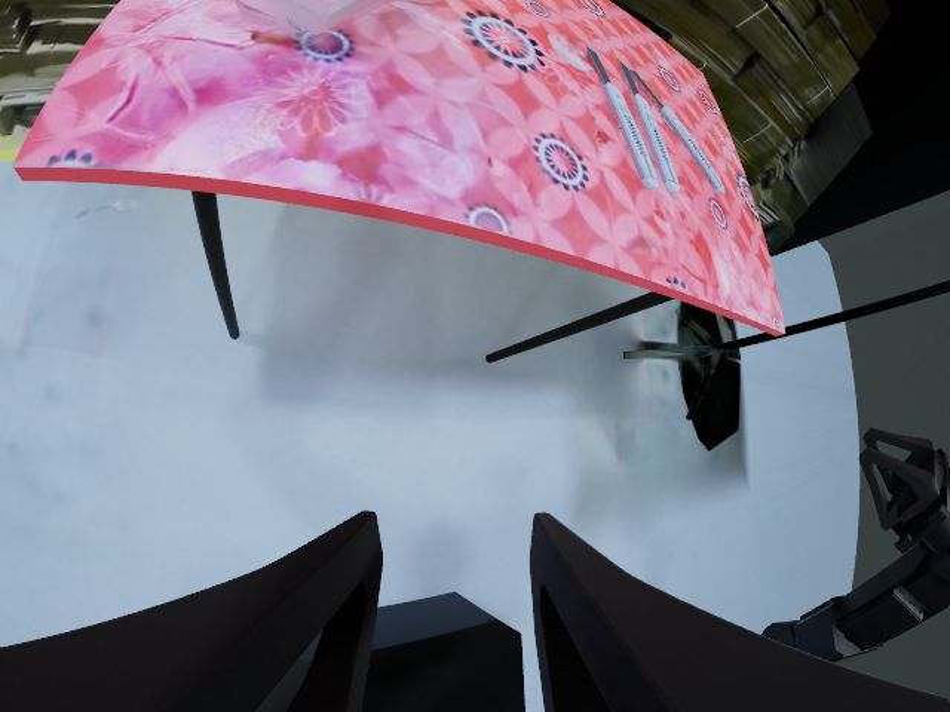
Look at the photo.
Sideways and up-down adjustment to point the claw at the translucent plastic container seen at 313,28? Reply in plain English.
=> For a straight-on approach to the translucent plastic container seen at 313,28, shift the end effector 0.112 m to the left and 0.225 m up.
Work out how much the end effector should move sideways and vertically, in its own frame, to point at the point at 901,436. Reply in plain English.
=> In the gripper's own frame, pointing the fingers straight at the point at 901,436 calls for a shift of 0.410 m to the right and 0.082 m down.
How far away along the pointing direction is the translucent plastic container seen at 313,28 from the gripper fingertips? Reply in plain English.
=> The forward distance from the fingertips along the gripper's axis to the translucent plastic container seen at 313,28 is 0.208 m.
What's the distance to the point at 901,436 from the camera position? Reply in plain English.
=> Measured from the camera, the point at 901,436 is 0.239 m away.
